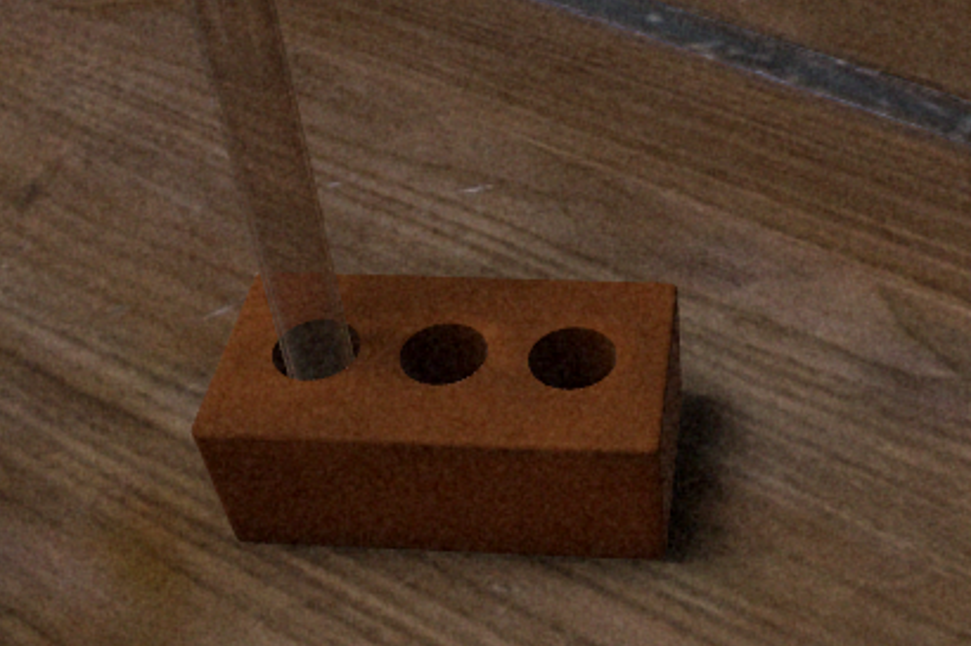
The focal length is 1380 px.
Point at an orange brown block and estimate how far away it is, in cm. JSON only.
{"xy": [569, 464], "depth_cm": 28.9}
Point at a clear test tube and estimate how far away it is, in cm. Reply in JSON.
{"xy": [301, 280], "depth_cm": 28.9}
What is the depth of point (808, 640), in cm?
29.7
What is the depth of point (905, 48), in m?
0.450
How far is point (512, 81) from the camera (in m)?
0.443
